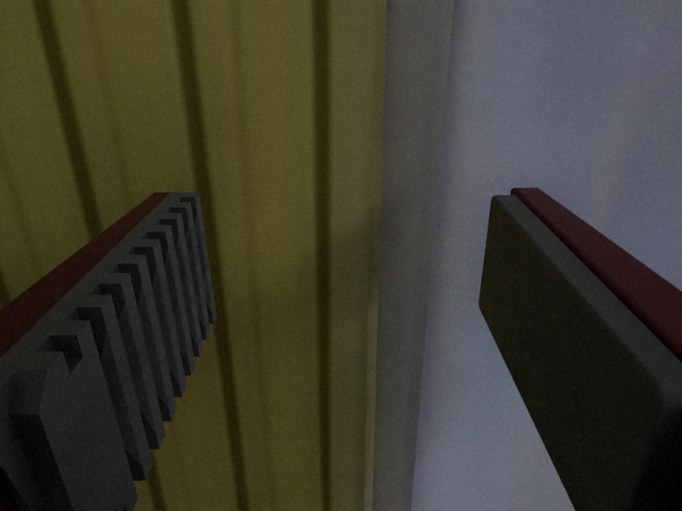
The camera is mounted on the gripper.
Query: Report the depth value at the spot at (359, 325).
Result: 12.0 cm.
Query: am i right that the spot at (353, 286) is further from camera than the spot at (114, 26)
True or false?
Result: True.
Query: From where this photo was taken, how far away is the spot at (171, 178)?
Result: 10.4 cm.
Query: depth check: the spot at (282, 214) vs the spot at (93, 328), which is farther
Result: The spot at (282, 214).
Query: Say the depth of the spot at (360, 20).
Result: 9.1 cm.
